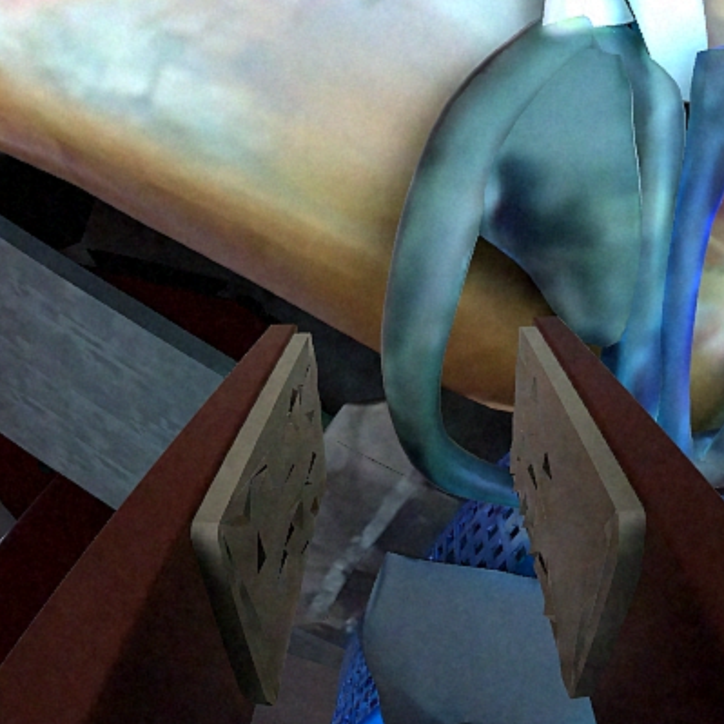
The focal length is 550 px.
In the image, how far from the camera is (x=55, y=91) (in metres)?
0.089

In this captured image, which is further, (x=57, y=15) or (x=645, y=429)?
(x=57, y=15)

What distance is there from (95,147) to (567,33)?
0.091 metres

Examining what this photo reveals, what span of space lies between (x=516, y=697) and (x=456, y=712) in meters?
0.037

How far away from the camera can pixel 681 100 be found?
2.72 inches

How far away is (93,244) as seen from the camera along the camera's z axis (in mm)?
869

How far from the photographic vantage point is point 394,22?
78 millimetres

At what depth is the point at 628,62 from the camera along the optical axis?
0.224 ft

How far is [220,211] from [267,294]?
31.08 inches

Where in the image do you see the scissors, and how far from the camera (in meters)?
(590, 162), 0.071 meters

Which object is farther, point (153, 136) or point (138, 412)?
point (138, 412)

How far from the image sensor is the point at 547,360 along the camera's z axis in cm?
5.7

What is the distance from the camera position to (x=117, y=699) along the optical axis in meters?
0.023

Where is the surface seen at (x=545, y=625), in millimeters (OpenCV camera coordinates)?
(82, 123, 227)

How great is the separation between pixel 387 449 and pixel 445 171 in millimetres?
386

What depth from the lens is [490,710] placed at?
0.226 meters

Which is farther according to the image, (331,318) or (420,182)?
(331,318)

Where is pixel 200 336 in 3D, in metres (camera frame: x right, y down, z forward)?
(-0.196, -0.029, 0.651)
